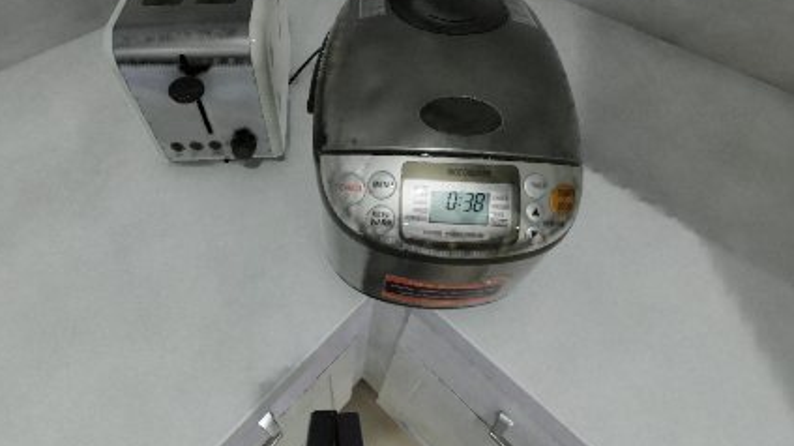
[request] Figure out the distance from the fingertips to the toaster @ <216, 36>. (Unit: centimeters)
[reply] Roughly 35.9cm.
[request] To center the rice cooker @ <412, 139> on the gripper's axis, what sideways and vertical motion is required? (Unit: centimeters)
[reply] Right 5.0cm, up 7.3cm.
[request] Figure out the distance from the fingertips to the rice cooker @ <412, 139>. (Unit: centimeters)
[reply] Roughly 21.5cm.
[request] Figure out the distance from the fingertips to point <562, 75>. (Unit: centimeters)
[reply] Roughly 33.0cm.
